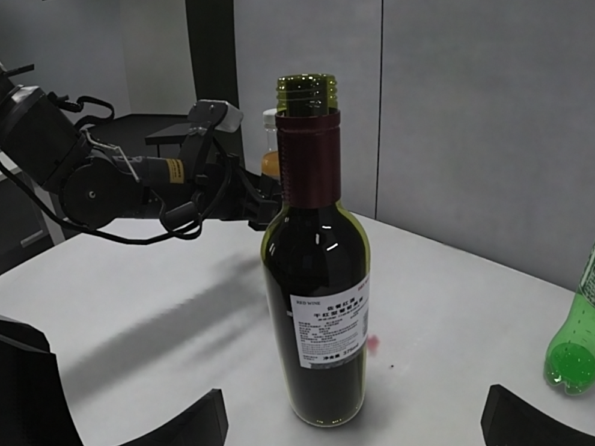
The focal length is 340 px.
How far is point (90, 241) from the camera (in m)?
0.48
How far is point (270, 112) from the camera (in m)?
0.34
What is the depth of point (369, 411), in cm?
25.0
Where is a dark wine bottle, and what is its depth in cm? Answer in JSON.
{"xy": [309, 315], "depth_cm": 17.1}
